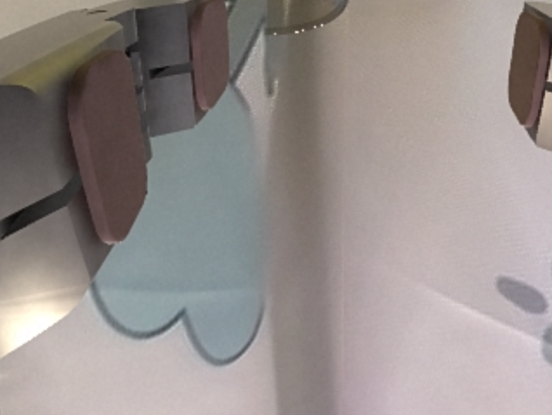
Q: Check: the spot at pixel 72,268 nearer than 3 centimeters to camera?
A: no
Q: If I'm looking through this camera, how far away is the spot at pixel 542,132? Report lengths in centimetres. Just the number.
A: 10.4
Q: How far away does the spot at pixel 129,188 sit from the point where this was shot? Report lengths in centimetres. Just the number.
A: 8.0
